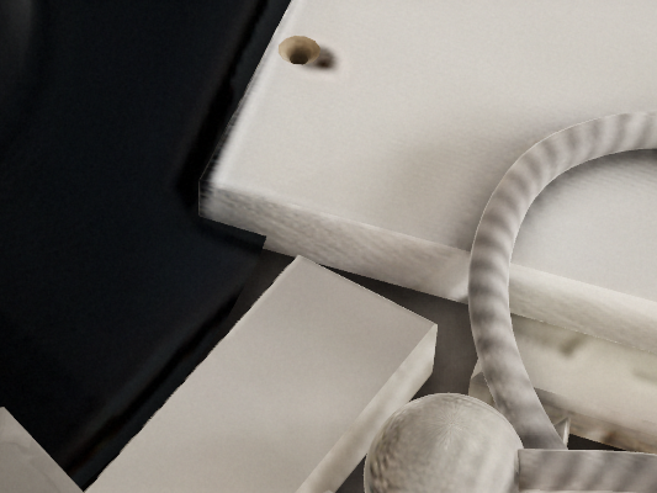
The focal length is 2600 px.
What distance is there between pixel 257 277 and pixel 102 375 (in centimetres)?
3.9

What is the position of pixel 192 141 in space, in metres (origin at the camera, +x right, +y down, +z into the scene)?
(-0.026, -0.020, 0.501)

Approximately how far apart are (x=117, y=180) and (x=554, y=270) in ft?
0.281

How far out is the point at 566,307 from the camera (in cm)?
47.3

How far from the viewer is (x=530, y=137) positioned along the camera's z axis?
1.616 feet

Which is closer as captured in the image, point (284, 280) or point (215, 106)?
point (284, 280)

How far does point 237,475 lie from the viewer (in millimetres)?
435

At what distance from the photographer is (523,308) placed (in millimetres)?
477

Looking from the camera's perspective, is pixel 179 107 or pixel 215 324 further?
pixel 179 107

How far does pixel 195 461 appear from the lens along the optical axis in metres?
0.437

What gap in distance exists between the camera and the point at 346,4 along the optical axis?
516mm

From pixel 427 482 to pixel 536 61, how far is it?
0.115m

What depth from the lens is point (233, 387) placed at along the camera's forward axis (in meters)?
0.448

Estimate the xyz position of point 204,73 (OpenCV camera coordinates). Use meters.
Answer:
(-0.025, -0.034, 0.514)

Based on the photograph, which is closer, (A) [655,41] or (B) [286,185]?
(B) [286,185]

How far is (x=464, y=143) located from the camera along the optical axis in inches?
19.31

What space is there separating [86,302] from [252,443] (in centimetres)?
5.0
